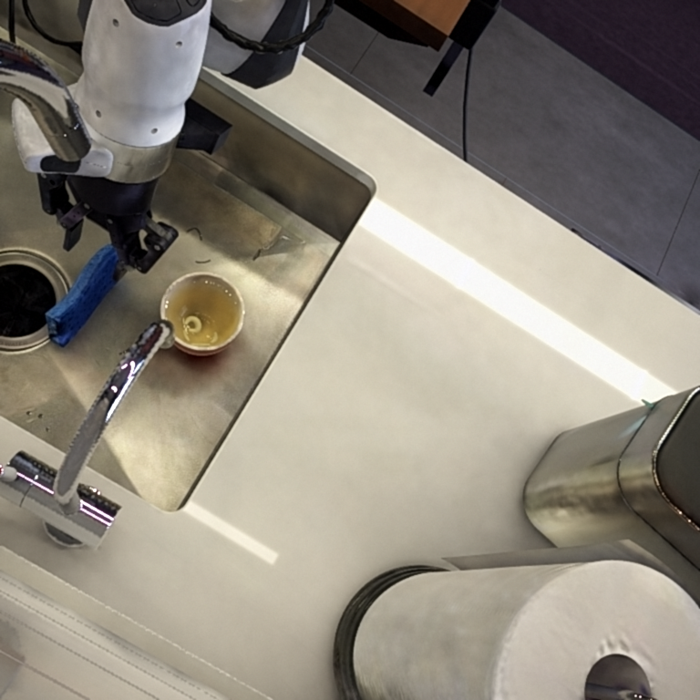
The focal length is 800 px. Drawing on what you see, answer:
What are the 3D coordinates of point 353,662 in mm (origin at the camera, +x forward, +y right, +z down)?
(694, 3, 269)

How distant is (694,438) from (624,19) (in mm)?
1975

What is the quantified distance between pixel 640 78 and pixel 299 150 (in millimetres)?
1654

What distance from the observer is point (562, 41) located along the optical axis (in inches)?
85.63

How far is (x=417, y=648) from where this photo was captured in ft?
1.802

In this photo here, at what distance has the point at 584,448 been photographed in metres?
0.750

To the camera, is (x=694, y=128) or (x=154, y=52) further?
(x=694, y=128)

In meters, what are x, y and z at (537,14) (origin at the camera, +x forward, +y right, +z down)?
(2.177, 0.507, -0.910)

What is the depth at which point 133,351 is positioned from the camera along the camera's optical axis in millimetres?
523

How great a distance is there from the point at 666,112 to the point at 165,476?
1875 mm

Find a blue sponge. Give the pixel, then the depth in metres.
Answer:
(66, 310), 0.849 metres

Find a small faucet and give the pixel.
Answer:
(73, 519)

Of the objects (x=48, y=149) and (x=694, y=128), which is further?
(x=694, y=128)

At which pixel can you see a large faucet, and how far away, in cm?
(71,138), 52.2 cm

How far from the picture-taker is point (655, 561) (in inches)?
19.09

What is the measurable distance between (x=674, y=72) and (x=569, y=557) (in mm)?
2080

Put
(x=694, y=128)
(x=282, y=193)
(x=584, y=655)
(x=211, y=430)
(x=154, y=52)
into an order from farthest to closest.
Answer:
(x=694, y=128)
(x=282, y=193)
(x=211, y=430)
(x=154, y=52)
(x=584, y=655)

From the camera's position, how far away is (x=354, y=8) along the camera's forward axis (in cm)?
104.0

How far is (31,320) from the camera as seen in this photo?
3.065ft

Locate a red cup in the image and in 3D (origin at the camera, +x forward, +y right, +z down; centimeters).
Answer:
(198, 332), at (89.4, -16.9, -2.0)

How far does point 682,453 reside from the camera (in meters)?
0.628
